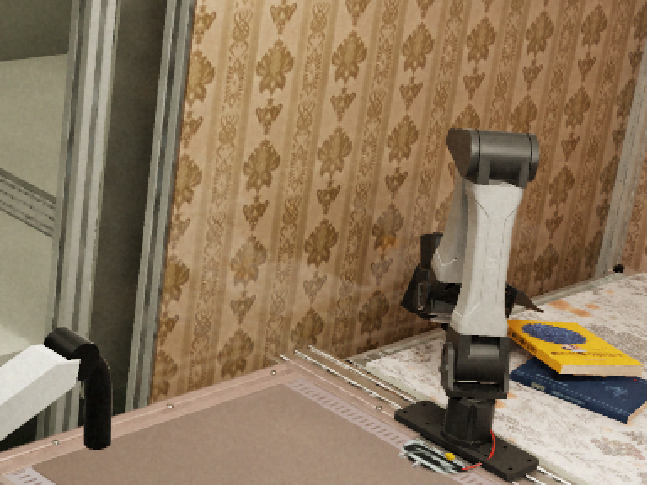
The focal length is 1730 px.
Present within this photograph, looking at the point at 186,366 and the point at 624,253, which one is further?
the point at 624,253

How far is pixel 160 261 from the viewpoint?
87.29 inches

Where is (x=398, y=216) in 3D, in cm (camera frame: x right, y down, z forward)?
(11.0, -3.8, 253.4)

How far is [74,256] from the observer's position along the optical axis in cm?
228.9

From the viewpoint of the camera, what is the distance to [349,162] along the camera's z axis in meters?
2.407

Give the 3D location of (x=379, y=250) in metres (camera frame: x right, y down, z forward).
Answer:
(0.083, 0.011, 2.531)

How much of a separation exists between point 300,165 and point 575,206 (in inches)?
28.10

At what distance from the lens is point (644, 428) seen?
2372 millimetres

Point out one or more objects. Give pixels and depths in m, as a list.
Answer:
- dark blue book [620, 406]: 2.397 m
- yellow book [570, 352]: 2.492 m

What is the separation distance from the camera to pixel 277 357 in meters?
2.436

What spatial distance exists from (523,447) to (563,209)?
686 mm

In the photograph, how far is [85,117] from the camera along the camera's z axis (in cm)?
221.7

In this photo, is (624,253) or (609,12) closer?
(609,12)

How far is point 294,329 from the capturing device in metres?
2.449

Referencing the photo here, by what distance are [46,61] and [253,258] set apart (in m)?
1.443

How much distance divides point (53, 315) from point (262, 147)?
36.7 centimetres

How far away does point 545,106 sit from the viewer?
8.900 ft

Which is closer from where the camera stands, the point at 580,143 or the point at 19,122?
the point at 580,143
